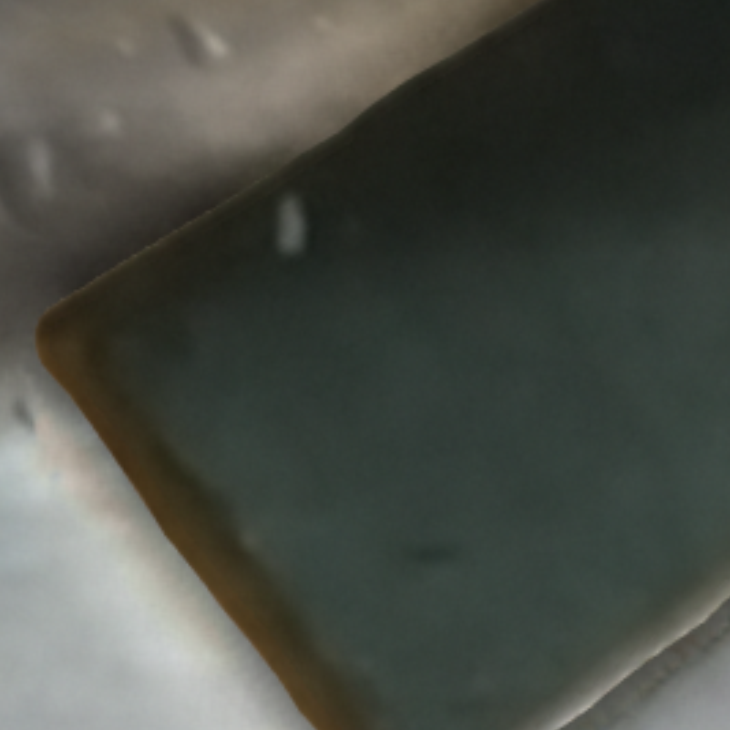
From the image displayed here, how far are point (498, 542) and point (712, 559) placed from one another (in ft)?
0.087

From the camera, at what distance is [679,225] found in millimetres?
284

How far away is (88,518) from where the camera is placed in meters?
0.308

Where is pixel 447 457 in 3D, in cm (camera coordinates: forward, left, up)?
(28.5, -1.0, -1.1)

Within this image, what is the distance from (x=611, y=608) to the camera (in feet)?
0.929

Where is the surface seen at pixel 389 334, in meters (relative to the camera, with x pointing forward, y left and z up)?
(0.286, -0.003, 0.004)

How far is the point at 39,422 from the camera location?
0.308m

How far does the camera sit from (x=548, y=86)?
0.935 ft

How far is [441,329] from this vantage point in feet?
0.938

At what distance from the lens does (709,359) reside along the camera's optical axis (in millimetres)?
283

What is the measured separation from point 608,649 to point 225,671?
54 mm

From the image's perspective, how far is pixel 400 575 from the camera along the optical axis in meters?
0.285
